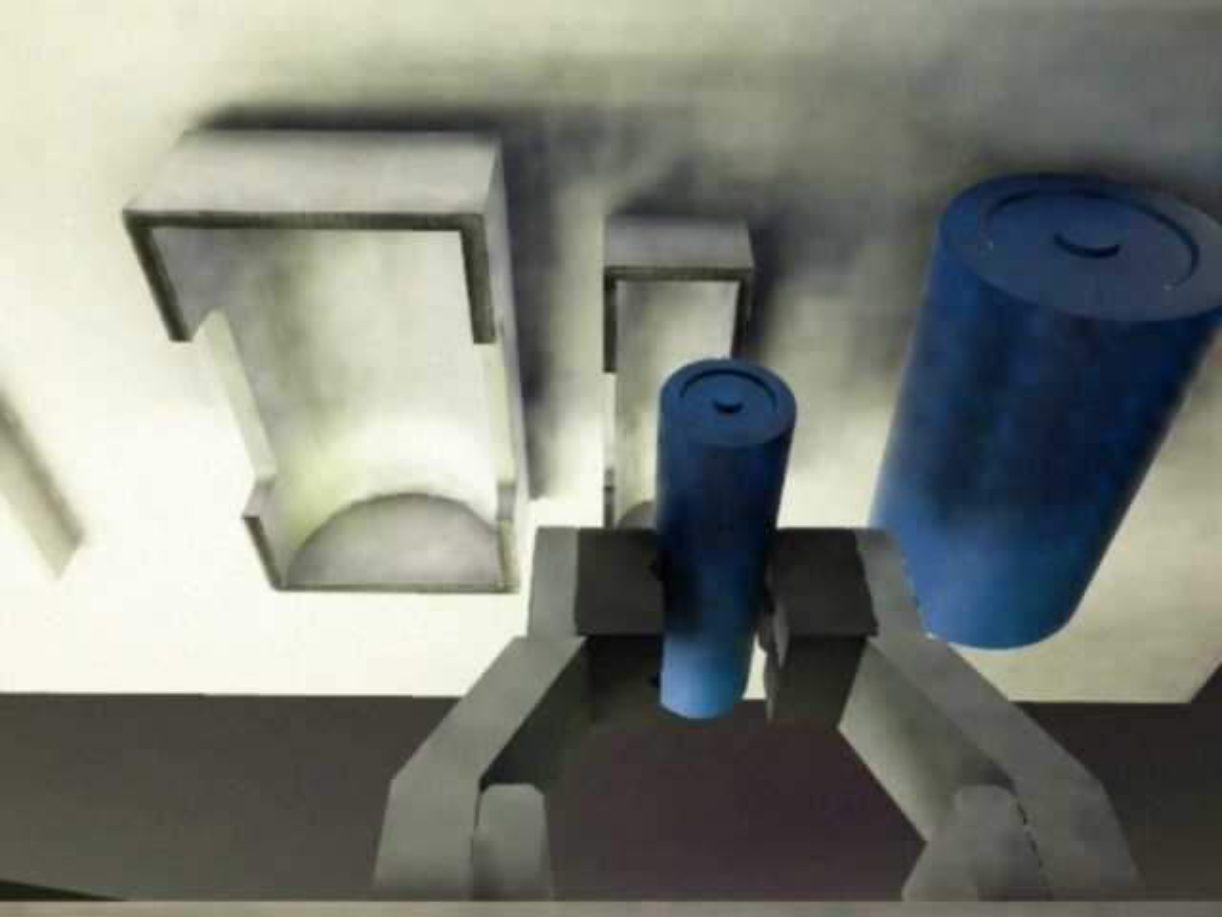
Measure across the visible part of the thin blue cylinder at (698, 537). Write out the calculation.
Actual size ≈ 1.3 cm
Edge pixels: (657, 534), (773, 543)
Size in pixels = √((773 - 657)² + (543 - 534)²) = 116 px
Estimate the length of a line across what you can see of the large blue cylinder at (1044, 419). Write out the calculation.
Actual size ≈ 6.4 cm
Edge pixels: (990, 649), (1103, 177)
Size in pixels = √((1103 - 990)² + (649 - 177)²) = 485 px
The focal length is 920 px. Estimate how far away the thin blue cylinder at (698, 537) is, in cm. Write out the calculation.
Distance = focal length × actual size / size in pixels = 920 × 1.3 / 116 = 10.3 cm
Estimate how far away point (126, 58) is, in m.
0.109
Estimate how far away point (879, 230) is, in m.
0.124
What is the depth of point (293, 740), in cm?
23.0
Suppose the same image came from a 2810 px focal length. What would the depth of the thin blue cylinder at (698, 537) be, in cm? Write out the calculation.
Distance = focal length × actual size / size in pixels = 2810 × 1.3 / 116 = 31.5 cm
